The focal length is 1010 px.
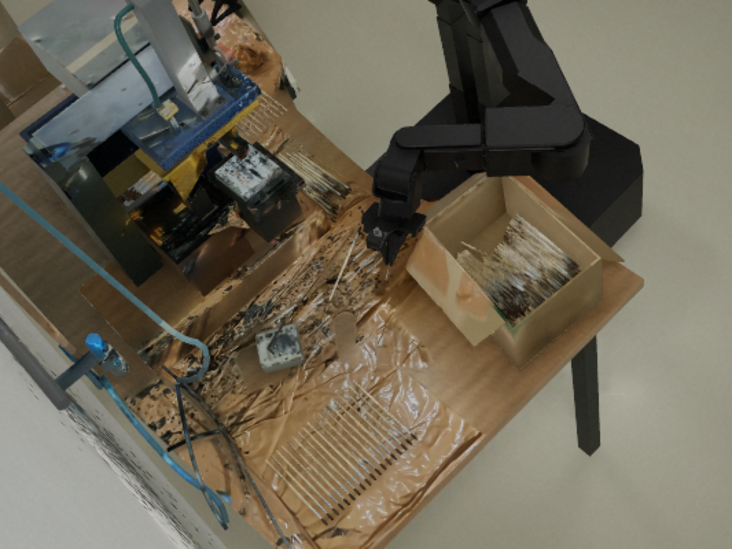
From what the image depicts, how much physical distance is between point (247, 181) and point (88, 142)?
312 mm

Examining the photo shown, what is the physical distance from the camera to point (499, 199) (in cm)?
201.3

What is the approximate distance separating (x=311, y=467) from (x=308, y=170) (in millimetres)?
689

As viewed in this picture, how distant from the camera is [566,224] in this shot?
185.8 centimetres

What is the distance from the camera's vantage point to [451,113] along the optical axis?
2.872 meters

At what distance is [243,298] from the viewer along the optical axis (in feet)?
6.783

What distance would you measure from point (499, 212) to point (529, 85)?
0.356 meters

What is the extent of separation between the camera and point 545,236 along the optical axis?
1.956m

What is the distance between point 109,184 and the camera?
1.859 m

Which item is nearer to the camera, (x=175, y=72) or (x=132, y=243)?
(x=175, y=72)

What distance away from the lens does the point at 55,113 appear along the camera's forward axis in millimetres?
2336

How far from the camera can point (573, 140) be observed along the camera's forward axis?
165.6cm

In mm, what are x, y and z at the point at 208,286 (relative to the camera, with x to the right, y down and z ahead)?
(-312, 23, 2013)

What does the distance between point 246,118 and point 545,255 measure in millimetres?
811

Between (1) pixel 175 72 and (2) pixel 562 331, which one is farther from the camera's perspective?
(2) pixel 562 331

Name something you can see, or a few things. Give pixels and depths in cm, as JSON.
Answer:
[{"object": "grey block", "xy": [283, 343], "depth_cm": 198.2}, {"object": "machine", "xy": [186, 104], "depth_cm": 179.1}]

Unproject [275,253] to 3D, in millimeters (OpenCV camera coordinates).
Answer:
(-183, -43, 2053)

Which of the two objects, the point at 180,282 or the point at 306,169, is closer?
the point at 180,282
